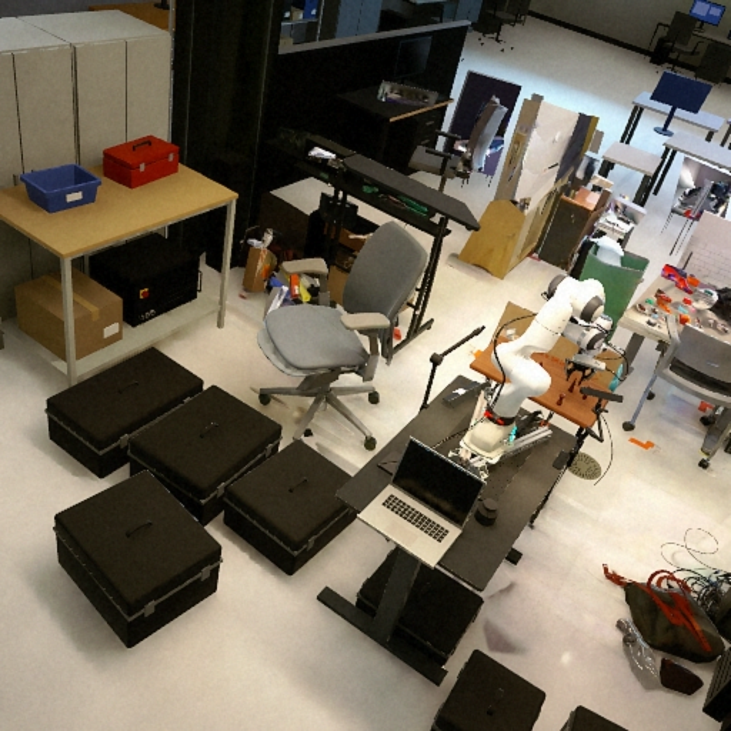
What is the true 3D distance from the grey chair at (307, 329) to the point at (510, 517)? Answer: Around 1.48 m
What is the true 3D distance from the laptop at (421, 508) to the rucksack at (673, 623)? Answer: Around 1.40 m
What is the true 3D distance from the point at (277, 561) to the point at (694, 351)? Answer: Around 2.60 m
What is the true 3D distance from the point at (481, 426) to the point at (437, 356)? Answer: Around 0.34 m
